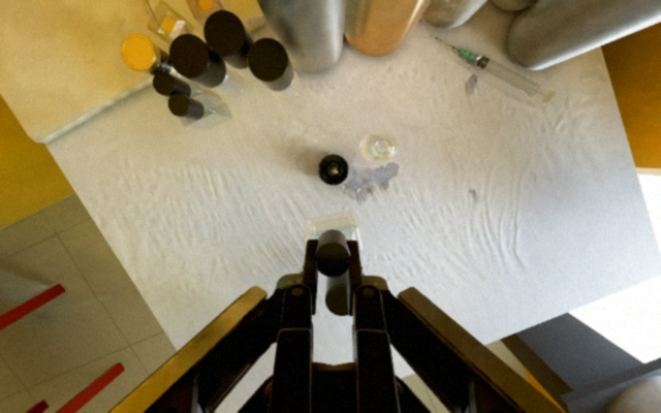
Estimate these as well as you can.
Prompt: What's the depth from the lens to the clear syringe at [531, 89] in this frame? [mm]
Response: 294 mm.

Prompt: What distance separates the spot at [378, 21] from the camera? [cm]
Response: 21.9 cm.

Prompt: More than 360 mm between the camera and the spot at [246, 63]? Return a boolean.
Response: False

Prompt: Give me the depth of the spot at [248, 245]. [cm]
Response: 34.3 cm.

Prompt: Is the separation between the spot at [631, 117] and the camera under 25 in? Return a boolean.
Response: True

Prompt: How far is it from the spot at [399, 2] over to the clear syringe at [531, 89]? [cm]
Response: 19.8 cm.

